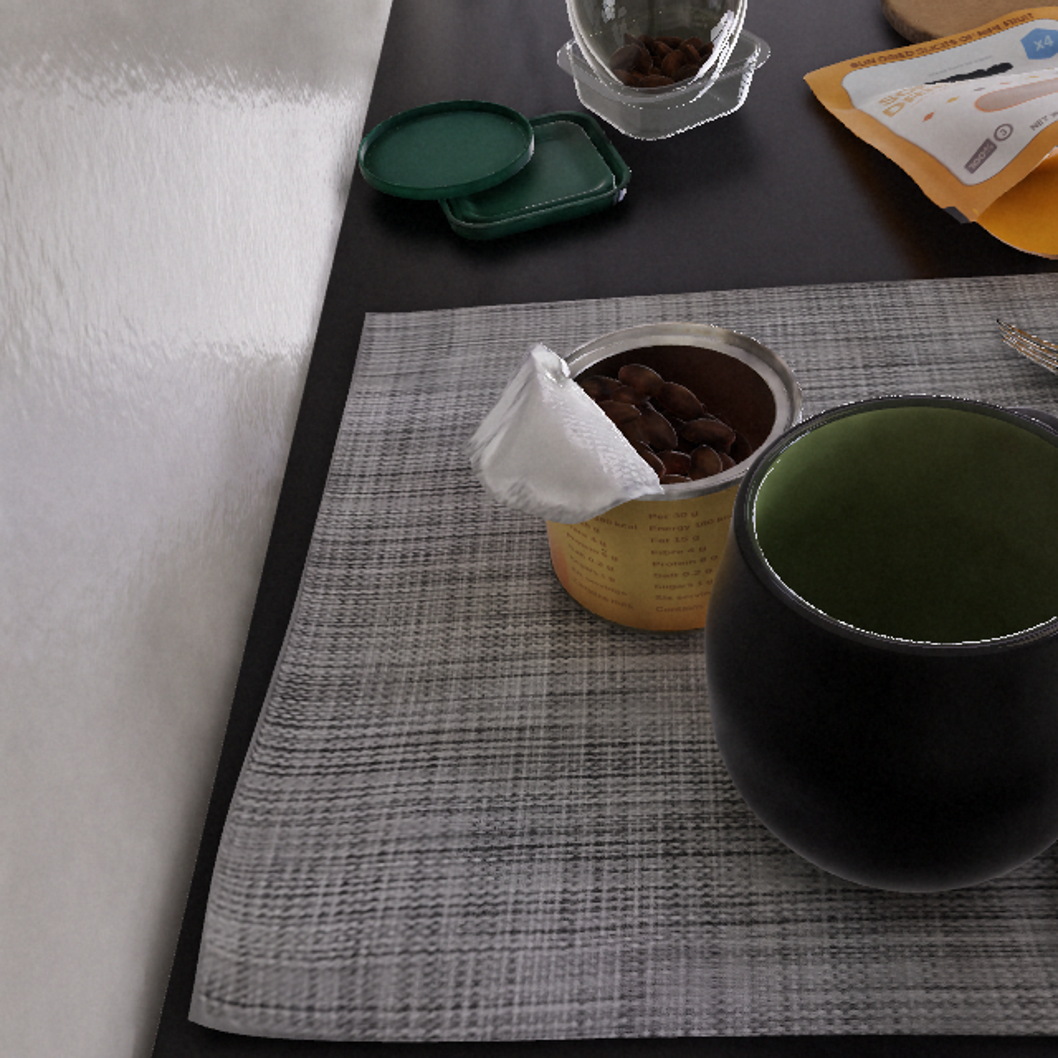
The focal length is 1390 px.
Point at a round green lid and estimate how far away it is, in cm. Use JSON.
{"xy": [409, 162], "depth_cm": 67.4}
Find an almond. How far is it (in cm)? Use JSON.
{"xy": [711, 435], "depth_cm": 45.6}
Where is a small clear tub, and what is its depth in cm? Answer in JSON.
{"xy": [660, 111], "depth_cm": 66.7}
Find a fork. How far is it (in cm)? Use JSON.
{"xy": [1029, 349], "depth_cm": 50.9}
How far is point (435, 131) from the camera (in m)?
0.69
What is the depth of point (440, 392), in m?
0.55
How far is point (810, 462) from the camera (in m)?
0.36
